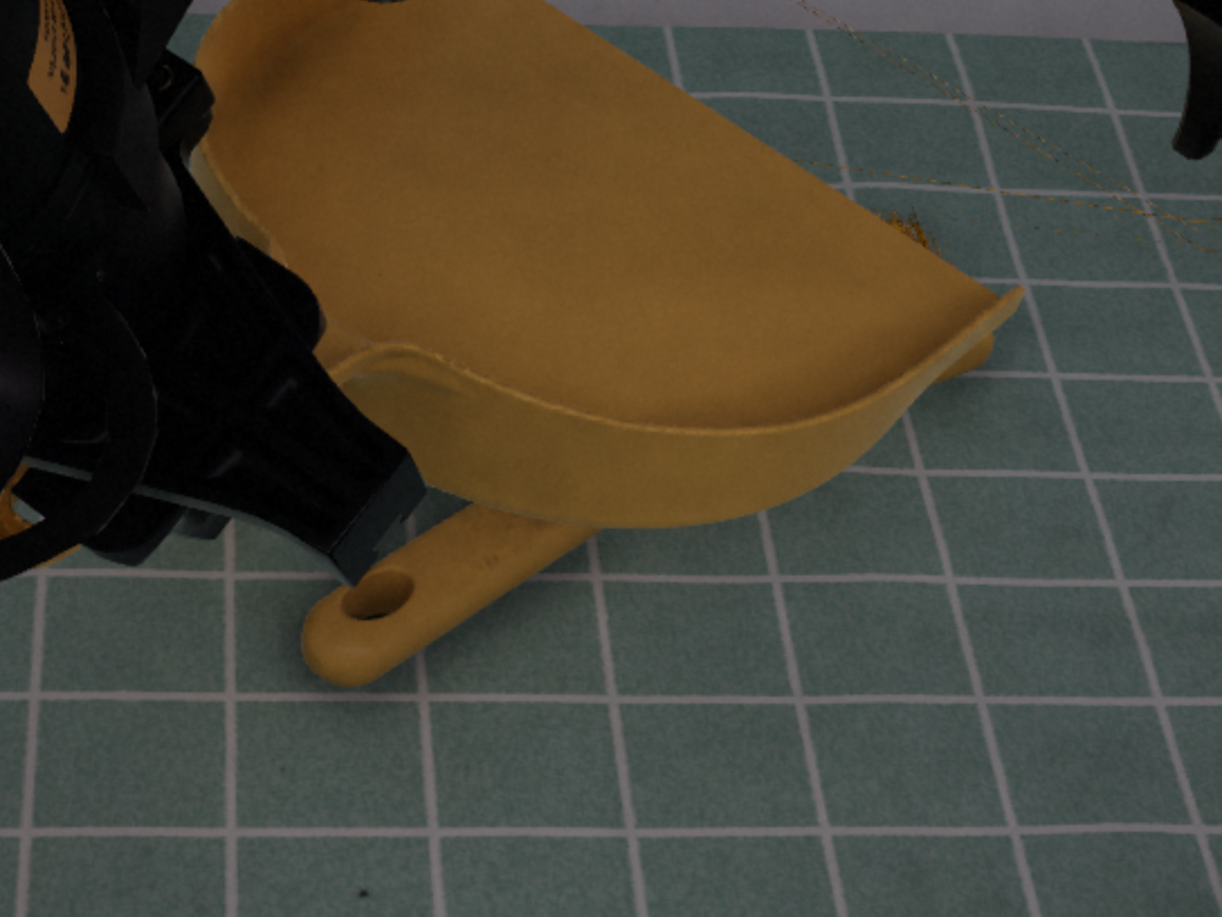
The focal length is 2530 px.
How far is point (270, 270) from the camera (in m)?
0.415
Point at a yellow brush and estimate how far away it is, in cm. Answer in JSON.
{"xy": [436, 592], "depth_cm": 62.7}
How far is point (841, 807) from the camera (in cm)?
61.6
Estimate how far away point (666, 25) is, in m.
0.827
